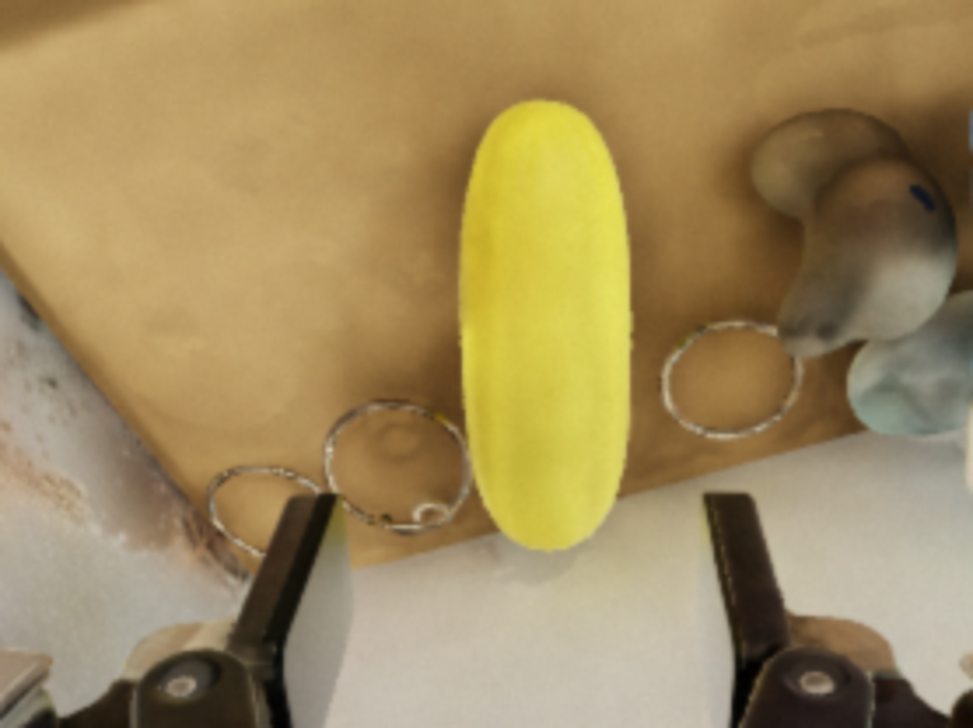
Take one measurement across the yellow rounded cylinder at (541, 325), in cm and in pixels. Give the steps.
Real size ≈ 3.0 cm
Endpoints: (462, 325), (630, 325)
Size in the image = 630 - 462 = 168 px
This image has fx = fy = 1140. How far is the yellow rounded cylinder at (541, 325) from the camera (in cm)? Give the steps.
Depth = focal length · real size / size in the image = 1140 · 3.0 / 168 = 20.4 cm
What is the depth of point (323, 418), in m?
0.242
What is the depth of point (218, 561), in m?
0.271
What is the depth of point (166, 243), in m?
0.212
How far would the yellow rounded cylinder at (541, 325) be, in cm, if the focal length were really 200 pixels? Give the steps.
Depth = focal length · real size / size in the image = 200 · 3.0 / 168 = 3.6 cm
